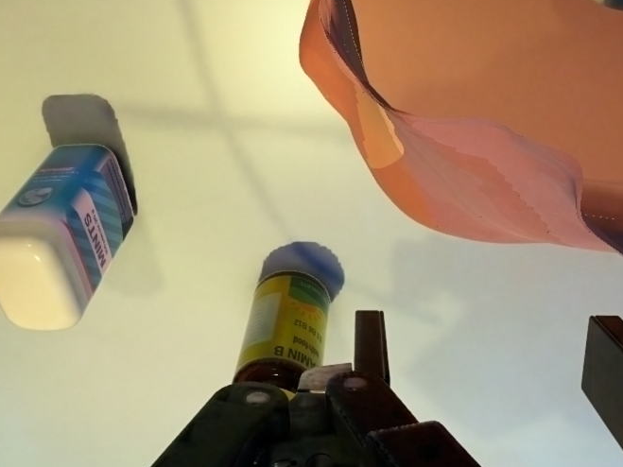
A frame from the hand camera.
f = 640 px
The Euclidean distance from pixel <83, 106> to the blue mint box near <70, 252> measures 90mm.
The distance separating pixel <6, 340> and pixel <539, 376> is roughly 382mm.
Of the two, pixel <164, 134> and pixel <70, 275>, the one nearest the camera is pixel <70, 275>.
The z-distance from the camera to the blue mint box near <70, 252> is 305mm.
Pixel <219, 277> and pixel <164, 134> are 103mm apart.
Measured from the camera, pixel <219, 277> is 412mm away.
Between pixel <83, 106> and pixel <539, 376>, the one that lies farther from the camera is pixel <539, 376>.
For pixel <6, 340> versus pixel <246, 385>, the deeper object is pixel <6, 340>.
